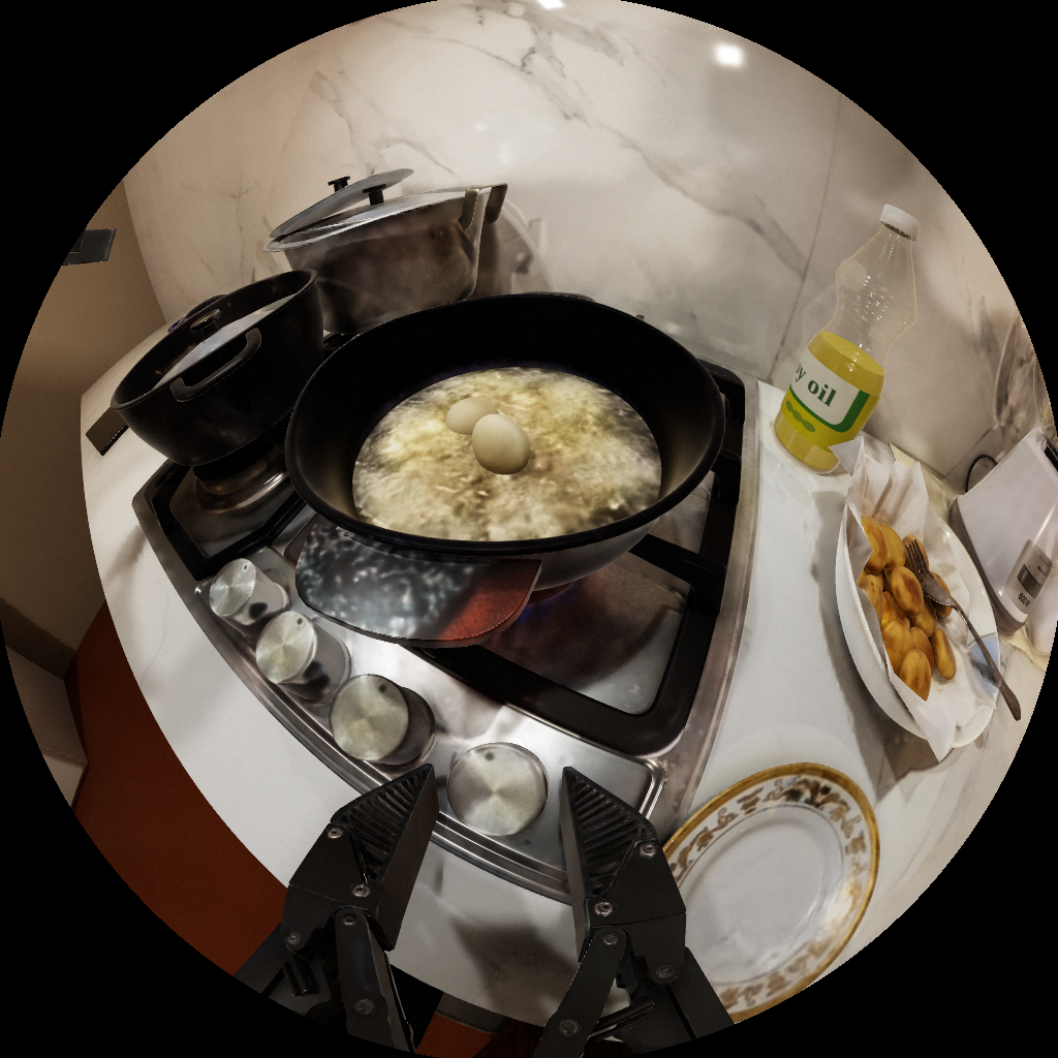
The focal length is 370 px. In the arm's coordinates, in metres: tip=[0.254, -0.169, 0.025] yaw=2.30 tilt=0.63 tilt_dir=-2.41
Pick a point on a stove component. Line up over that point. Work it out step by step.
Stove component: pixel (684, 661)
Where the gripper would land: (502, 784)
Gap right in the picture ≈ 0.092 m
Gap up in the picture ≈ 0.056 m
Picture right, in the arm's axes = (cos(yaw), sin(yaw)) = (cos(2.30), sin(2.30)) = (-0.666, 0.746)
Picture up, in the arm's axes = (-sin(yaw), cos(yaw)) = (-0.746, -0.666)
Move = gap right × picture right + gap up × picture up = 0.092 × (-0.666, 0.746) + 0.056 × (-0.746, -0.666) = (-0.103, 0.031) m
New position = tip + move = (0.254, -0.169) + (-0.103, 0.031) = (0.151, -0.138) m
Length of the move = √((-0.103)² + 0.031²) = 0.108 m
Lined up before moving (within 0.02 m)? 0.108 ≥ 0.02, so no
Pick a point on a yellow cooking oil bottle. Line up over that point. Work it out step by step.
Yellow cooking oil bottle: pixel (807, 418)
Where the gripper would land: (502, 784)
Gap right in the picture ≈ 0.245 m
Gap up in the picture ≈ 0.225 m
Picture right, in the arm's axes = (cos(yaw), sin(yaw)) = (cos(2.30), sin(2.30)) = (-0.666, 0.746)
Picture up, in the arm's axes = (-sin(yaw), cos(yaw)) = (-0.746, -0.666)
Move = gap right × picture right + gap up × picture up = 0.245 × (-0.666, 0.746) + 0.225 × (-0.746, -0.666) = (-0.331, 0.033) m
New position = tip + move = (0.254, -0.169) + (-0.331, 0.033) = (-0.077, -0.136) m
Length of the move = √((-0.331)² + 0.033²) = 0.333 m
Lined up before moving (within 0.02 m)? 0.333 ≥ 0.02, so no
